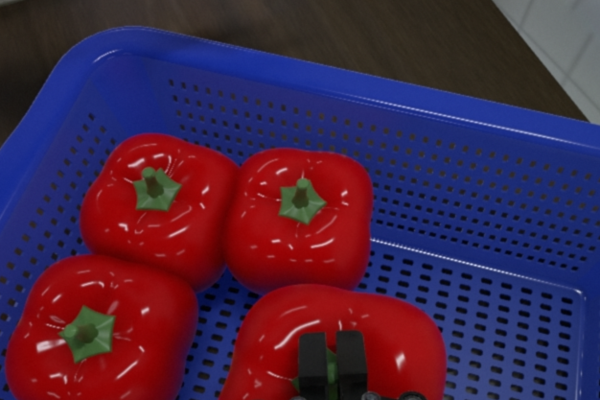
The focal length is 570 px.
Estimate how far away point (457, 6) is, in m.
0.464
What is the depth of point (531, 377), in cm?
32.5
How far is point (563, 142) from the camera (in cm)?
27.7
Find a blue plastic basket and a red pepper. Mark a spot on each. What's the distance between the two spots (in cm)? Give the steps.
Blue plastic basket: at (114, 80), depth ≈ 30.2 cm
Red pepper: at (277, 202), depth ≈ 27.4 cm
Gap across the image ≈ 11.0 cm
Depth gap = 30.2 - 27.4 = 2.8 cm
Distance = sqrt(gap across the image^2 + depth gap^2) = sqrt(11.0^2 + 2.8^2) = 11.4 cm
